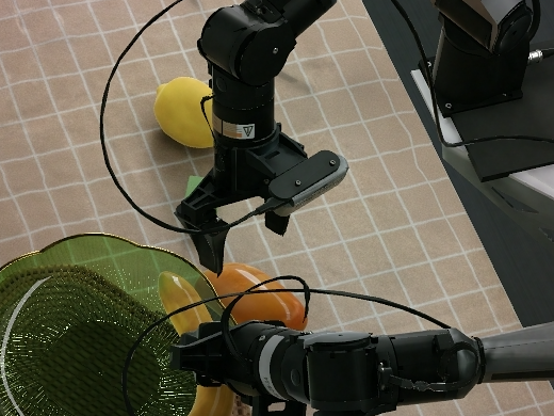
> Taking depth into account, what's the distance between the spot at x=283, y=388 and the spot at x=335, y=387, in meters? Just the number.
0.07
> Quick one: depth of the spot at x=509, y=228, in meters? Just the number.
3.36
> In terms of depth, which comes first from the camera: the spot at x=12, y=43 or the spot at x=283, y=388?
spot at x=283, y=388
